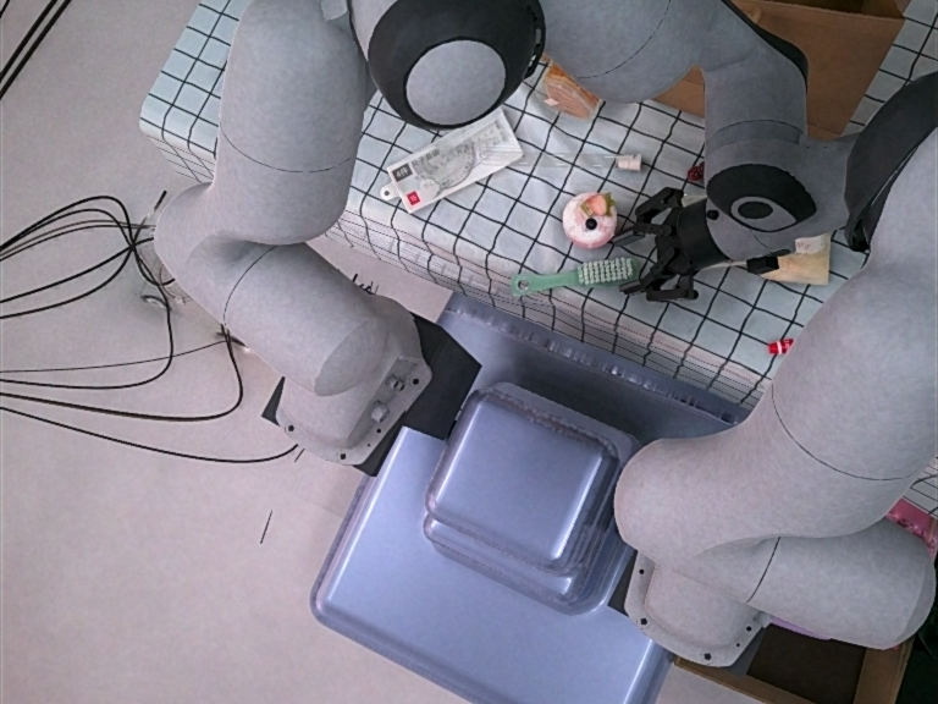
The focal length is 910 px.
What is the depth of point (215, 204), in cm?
75.2
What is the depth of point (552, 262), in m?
1.178
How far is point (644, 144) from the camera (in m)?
1.183
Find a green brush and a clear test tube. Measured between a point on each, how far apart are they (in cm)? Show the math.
Green brush: at (617, 268), depth ≈ 114.5 cm
Clear test tube: at (524, 157), depth ≈ 118.8 cm
Difference across the image ≈ 18.8 cm
Depth difference = 118.8 - 114.5 = 4.3 cm
Total distance = √(difference across the image² + depth difference²) = √(18.8² + 4.3²) = 19.3 cm
